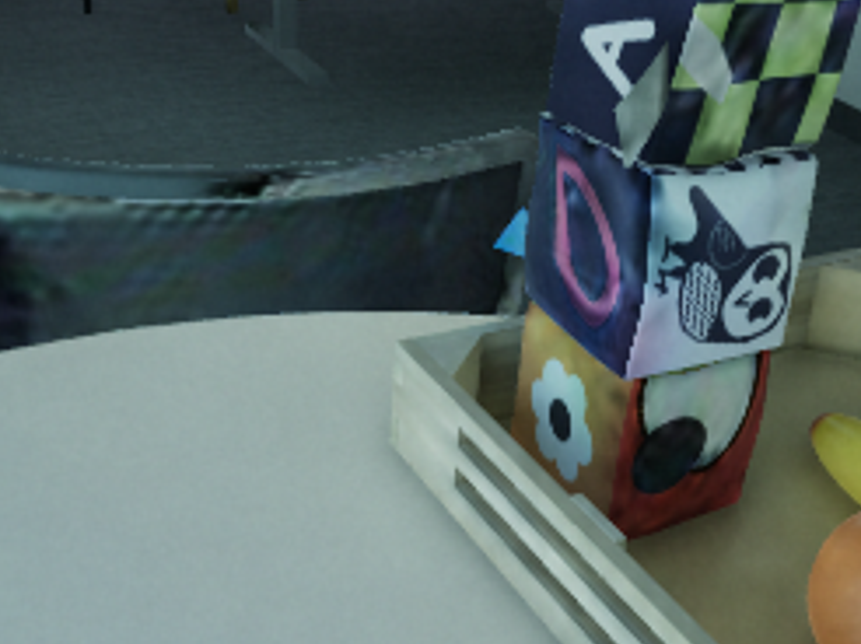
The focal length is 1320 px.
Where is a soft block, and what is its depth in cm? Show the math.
Position in the image: (733, 33)
Opposite edges: (563, 10), (843, 66)
Span in pixels = √((843 − 563)² + (66 − 10)²) = 286 px
Actual span ≈ 10.5 cm
Distance from the camera = focal length × actual span ÷ span in pixels = 1320 × 10.5 ÷ 286 = 48.5 cm
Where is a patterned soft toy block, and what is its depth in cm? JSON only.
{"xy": [684, 285], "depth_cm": 49.6}
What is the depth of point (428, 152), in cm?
94.0
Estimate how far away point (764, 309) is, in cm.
52.5
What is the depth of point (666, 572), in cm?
53.9
